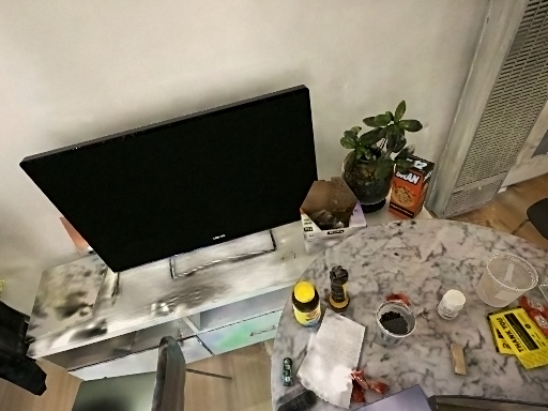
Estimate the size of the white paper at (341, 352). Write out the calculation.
Physical span ~ 22.6 cm
Edge pixels: (319, 396), (356, 323)
Span in the image = sqrt((356 - 319)**2 + (396 - 323)**2) = 82 px
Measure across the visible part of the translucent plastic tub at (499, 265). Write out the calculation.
Physical span ~ 16.1 cm
Edge pixels: (498, 307), (518, 255)
Span in the image = sqrt((518 - 498)**2 + (307 - 255)**2) = 56 px
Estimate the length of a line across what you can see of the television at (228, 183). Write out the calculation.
Physical span ~ 94.3 cm
Edge pixels: (71, 225), (315, 161)
Span in the image = sqrt((315 - 71)**2 + (225 - 161)**2) = 252 px
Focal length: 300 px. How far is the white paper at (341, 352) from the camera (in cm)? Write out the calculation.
Depth = focal length * physical span / span in the image = 300 * 22.6 / 82 = 82.7 cm
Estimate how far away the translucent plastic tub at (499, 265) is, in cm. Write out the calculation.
Depth = focal length * physical span / span in the image = 300 * 16.1 / 56 = 86.2 cm
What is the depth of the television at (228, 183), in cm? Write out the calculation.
Depth = focal length * physical span / span in the image = 300 * 94.3 / 252 = 112.3 cm
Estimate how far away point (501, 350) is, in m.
0.81
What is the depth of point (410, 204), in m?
1.24
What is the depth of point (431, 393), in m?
0.77
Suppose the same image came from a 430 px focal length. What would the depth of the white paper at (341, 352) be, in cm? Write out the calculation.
Depth = focal length * physical span / span in the image = 430 * 22.6 / 82 = 118.5 cm
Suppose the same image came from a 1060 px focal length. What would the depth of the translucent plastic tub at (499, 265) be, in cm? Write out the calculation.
Depth = focal length * physical span / span in the image = 1060 * 16.1 / 56 = 304.8 cm
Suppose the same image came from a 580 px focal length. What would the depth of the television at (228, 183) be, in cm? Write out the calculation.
Depth = focal length * physical span / span in the image = 580 * 94.3 / 252 = 217.0 cm
